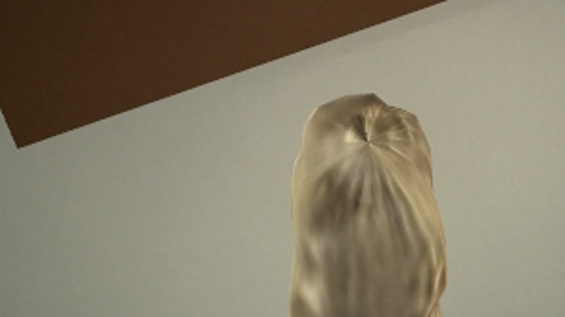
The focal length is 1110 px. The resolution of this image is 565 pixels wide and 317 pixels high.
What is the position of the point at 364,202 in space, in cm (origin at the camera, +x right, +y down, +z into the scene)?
(0.6, 0.3, 8.0)

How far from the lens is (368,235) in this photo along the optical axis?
0.256 feet

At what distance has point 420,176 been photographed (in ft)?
0.272

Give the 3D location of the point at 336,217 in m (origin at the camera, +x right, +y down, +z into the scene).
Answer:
(0.004, 0.004, 0.080)

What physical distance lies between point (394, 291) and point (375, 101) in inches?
0.92

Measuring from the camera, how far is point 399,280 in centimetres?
7.6

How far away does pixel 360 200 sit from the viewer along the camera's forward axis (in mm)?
80

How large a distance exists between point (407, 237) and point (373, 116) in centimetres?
1.7

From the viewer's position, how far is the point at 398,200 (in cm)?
7.9

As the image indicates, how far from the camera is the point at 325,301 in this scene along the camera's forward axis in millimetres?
82

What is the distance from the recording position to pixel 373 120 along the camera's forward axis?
0.090 m

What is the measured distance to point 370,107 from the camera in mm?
93

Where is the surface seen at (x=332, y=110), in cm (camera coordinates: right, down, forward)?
(0.4, -0.4, 9.5)

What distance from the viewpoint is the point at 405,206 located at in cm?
7.8
